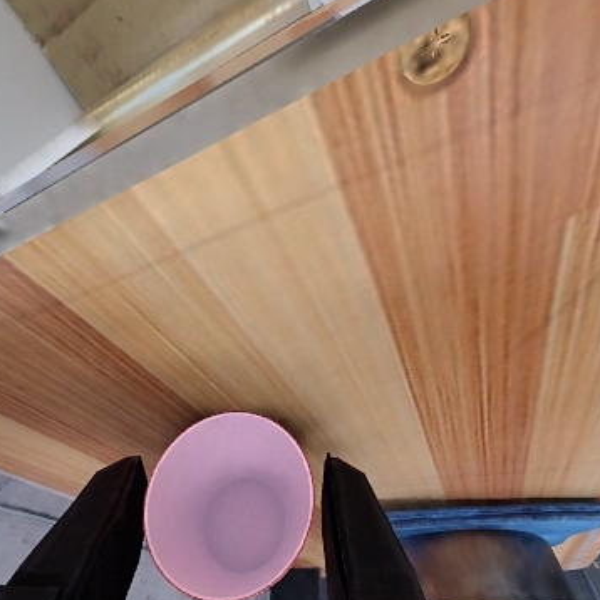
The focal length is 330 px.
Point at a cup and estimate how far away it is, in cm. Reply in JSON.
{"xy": [250, 468], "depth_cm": 12.5}
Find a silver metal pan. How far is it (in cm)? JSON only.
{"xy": [527, 558], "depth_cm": 13.8}
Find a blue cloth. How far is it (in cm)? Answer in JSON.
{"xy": [555, 527], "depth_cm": 14.2}
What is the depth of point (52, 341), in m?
0.078
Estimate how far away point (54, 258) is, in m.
0.061
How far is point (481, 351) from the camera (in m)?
0.076
